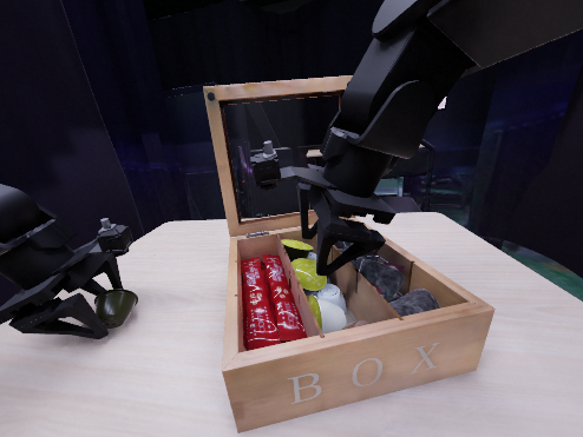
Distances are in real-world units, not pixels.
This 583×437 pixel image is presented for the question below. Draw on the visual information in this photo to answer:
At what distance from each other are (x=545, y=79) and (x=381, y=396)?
5.118ft

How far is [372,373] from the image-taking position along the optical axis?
19.6 cm

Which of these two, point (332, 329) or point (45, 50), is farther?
point (45, 50)

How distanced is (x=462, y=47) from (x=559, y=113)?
4.742ft

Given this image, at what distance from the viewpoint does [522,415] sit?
0.652 feet

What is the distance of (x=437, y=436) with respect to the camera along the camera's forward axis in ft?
0.606

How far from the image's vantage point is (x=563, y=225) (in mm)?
1128

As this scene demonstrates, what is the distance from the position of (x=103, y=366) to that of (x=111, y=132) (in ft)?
5.479

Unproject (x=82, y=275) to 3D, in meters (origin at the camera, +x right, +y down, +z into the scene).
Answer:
(-0.256, 0.068, 0.240)

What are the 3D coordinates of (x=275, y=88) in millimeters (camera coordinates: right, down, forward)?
(-30, -191, 317)

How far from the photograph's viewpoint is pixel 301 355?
16.9 cm

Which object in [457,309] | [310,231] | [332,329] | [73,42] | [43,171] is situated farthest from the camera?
[73,42]

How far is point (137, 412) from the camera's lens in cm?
19.5

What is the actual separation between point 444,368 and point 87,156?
5.074ft

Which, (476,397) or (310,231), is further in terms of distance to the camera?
(310,231)

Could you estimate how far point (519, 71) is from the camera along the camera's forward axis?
1121mm

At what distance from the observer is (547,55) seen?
1055mm
